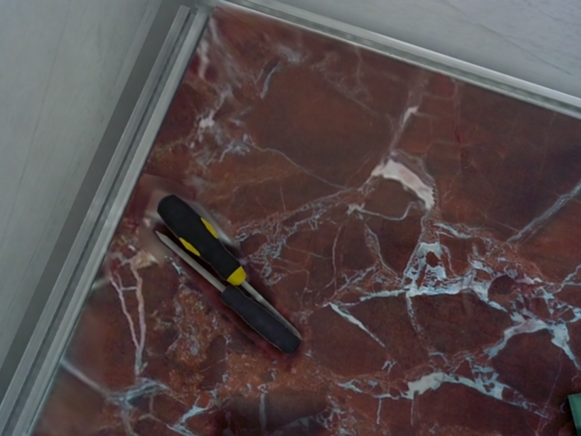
The spot at (81, 118) has a depth from the camera of 51.5 centimeters.
Comparing the spot at (8, 116) with the spot at (393, 363), the object at greater depth is the spot at (393, 363).
The segment joining the spot at (393, 363) and the black screwdriver at (289, 346) has a length of 9.5 centimeters.
The depth at the black screwdriver at (289, 346) is 47.4 centimeters.
Relative to the camera, the spot at (250, 419) sits at a depth of 47.5 centimeters.
From the viewpoint of this photo, the spot at (447, 289) is 52.0 centimeters away.
